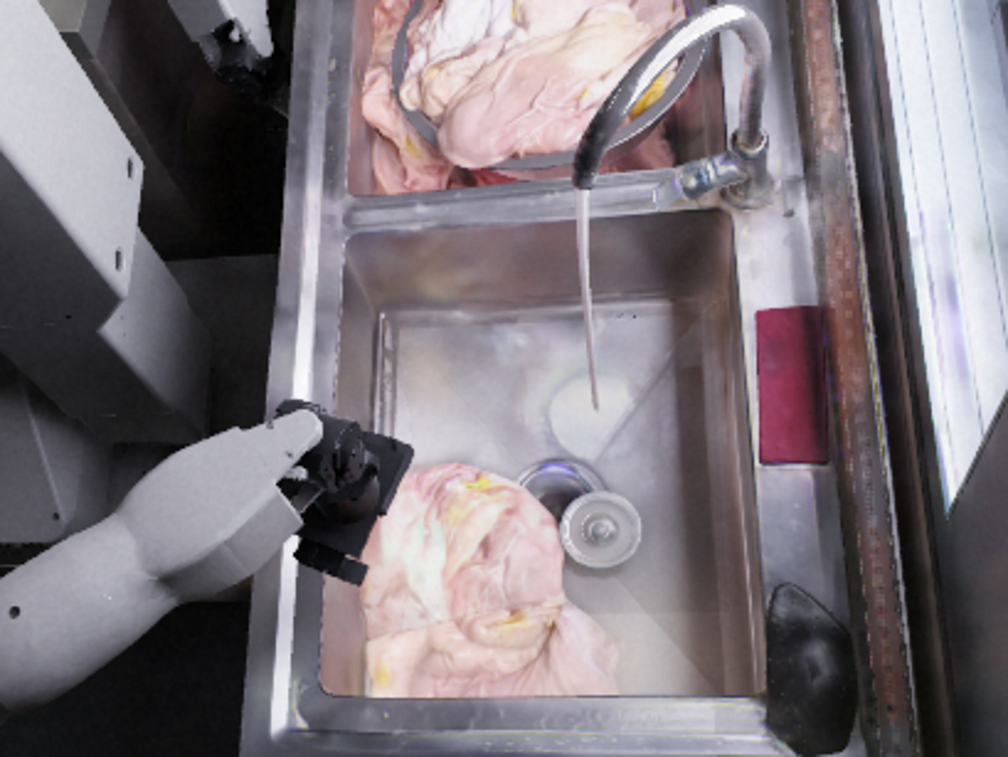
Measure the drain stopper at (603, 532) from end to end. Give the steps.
Actual span ≈ 8.5 cm
Endpoints: (572, 500), (628, 557)
Apparent span = √((628 − 572)² + (557 − 500)²) = 80 px
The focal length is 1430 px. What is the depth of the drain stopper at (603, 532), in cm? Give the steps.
Depth = focal length × actual span ÷ apparent span = 1430 × 8.5 ÷ 80 = 151.9 cm
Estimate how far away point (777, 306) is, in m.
1.403
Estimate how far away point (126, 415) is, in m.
1.968
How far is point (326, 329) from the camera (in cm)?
152.2
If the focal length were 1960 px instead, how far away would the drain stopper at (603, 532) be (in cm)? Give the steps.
Depth = focal length × actual span ÷ apparent span = 1960 × 8.5 ÷ 80 = 208.2 cm
